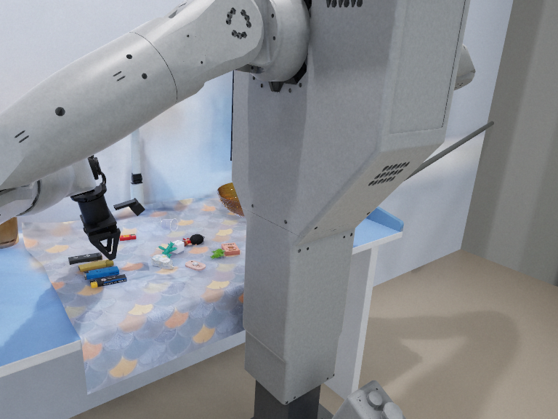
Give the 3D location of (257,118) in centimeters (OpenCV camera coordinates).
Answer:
(-4.1, -17.6, 88.3)

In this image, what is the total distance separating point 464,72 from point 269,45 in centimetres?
71.2

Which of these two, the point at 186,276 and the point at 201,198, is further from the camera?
the point at 201,198

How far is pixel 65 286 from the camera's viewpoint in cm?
105.5

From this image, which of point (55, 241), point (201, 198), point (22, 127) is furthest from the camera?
point (201, 198)

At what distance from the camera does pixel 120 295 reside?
1.034m

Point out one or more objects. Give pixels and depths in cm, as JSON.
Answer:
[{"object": "yellow disposable lighter", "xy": [107, 262], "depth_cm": 115.6}, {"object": "black disposable lighter", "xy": [88, 259], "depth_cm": 117.4}]

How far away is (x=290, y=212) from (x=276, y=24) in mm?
328

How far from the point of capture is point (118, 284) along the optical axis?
1081 mm

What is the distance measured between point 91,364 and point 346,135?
0.666 meters

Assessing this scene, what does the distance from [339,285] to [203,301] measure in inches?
12.28

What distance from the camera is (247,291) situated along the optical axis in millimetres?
1021

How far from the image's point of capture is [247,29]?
68.8 cm

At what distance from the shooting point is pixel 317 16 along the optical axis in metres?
0.721

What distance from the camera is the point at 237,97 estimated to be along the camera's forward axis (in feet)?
3.019

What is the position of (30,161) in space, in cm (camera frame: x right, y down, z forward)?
(-29.0, -5.6, 53.4)

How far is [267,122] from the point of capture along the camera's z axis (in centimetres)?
86.4

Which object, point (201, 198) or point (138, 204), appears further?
point (201, 198)
